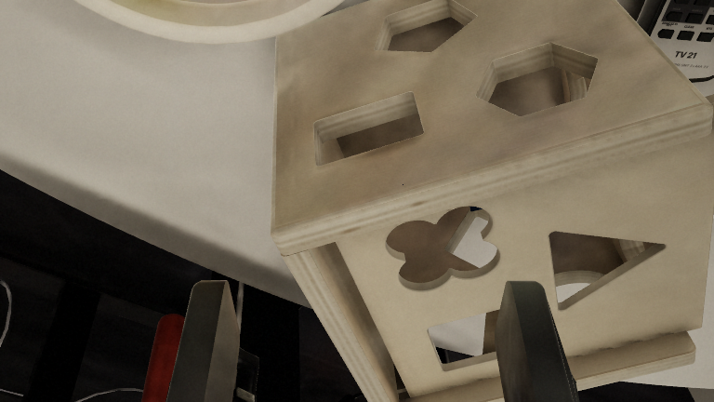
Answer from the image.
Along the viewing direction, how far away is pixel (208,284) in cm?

Roughly 12.0 centimetres

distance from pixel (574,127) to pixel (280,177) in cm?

Roughly 9.9 centimetres

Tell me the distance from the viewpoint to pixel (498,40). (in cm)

Roughly 24.4 centimetres

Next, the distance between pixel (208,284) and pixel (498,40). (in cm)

Roughly 16.8 centimetres

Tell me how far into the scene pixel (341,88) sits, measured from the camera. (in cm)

Roughly 25.4 centimetres

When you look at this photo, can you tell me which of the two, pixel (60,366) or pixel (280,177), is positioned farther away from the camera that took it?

Pixel (60,366)

